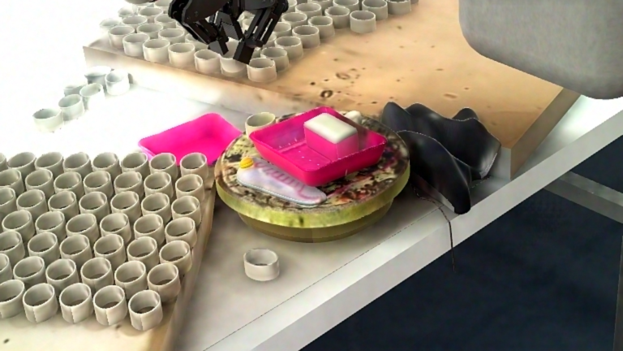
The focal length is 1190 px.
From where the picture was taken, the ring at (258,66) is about one hundred forty-one centimetres away.
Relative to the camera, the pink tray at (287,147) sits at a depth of one hundred twenty-three centimetres.
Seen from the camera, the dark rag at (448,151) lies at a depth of one hundred twenty-six centimetres.
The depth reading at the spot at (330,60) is one hundred forty-three centimetres.
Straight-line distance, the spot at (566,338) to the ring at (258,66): one hundred six centimetres.
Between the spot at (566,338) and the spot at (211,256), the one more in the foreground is the spot at (211,256).
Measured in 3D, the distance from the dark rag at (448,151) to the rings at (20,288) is forty-seven centimetres.
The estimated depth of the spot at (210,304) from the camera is one hundred eleven centimetres.
